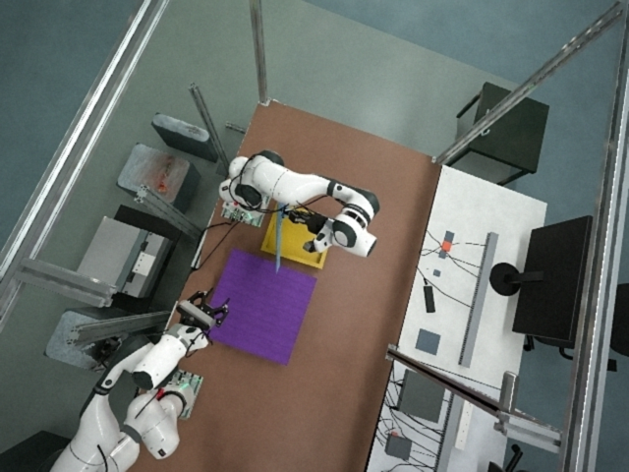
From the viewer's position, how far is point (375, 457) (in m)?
1.651

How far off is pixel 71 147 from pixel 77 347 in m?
1.712

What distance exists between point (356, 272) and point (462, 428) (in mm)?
991

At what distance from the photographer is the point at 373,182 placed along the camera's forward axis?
6.282 ft

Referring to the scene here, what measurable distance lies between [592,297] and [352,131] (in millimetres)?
1532

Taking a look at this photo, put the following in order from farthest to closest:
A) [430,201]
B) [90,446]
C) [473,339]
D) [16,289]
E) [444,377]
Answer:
[430,201] → [473,339] → [444,377] → [90,446] → [16,289]

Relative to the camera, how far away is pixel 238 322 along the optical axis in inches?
62.39

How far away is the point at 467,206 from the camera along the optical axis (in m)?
1.959

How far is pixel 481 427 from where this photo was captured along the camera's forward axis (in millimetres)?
1734

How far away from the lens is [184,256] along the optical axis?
244.2 centimetres

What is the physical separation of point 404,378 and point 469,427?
447 mm

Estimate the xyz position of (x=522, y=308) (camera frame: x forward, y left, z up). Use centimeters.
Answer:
(169.2, -111.2, -38.6)

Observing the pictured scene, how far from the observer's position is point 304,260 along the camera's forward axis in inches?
67.77

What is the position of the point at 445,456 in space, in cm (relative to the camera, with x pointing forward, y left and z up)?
(165.0, -68.4, -115.1)

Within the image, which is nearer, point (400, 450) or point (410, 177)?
point (400, 450)

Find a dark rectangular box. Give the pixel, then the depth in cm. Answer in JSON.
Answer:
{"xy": [421, 405], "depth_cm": 167.2}

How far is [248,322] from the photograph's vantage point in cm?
159.0

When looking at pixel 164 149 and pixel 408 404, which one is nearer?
pixel 408 404
